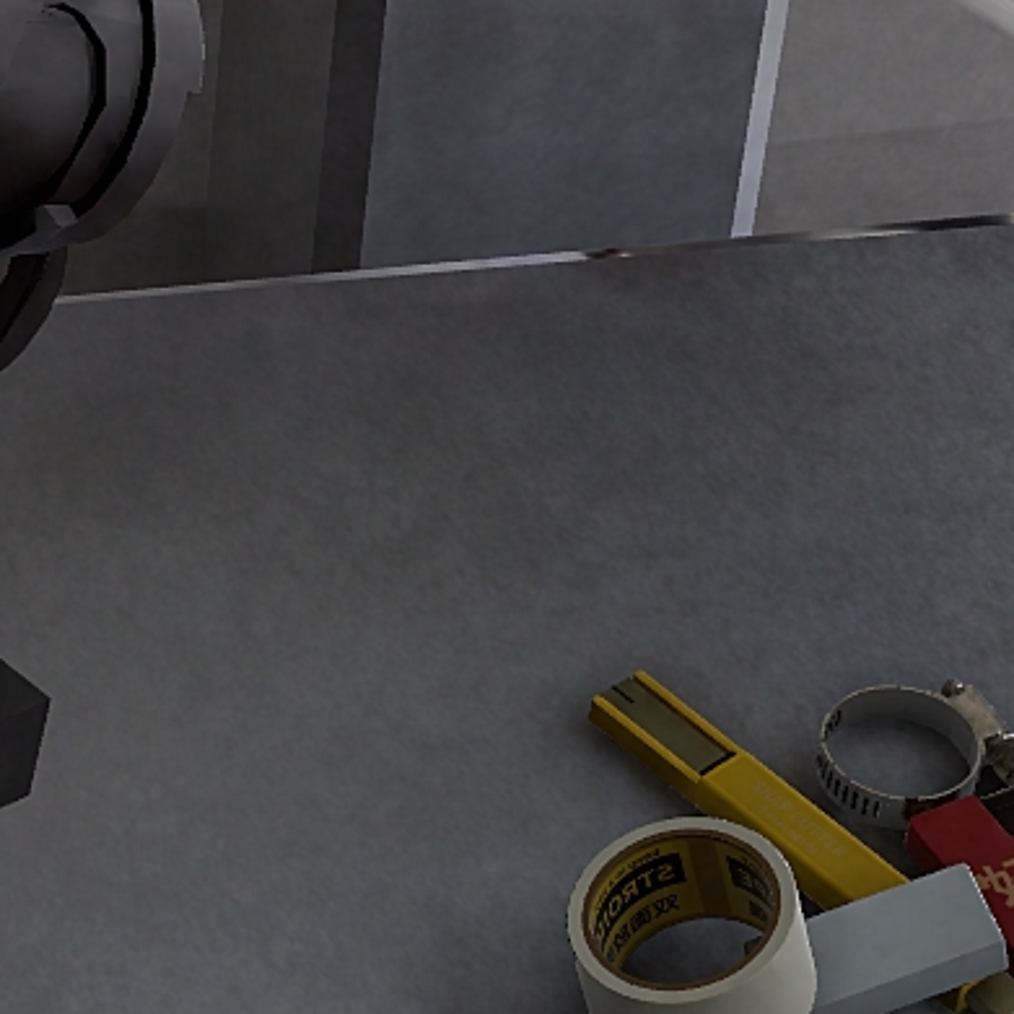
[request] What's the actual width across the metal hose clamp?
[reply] ~0.04 meters
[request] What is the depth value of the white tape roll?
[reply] ~1.32 meters
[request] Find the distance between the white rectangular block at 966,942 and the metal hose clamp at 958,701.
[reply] ~0.08 meters
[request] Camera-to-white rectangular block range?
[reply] ~1.31 meters
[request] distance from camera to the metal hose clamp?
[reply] ~1.38 meters
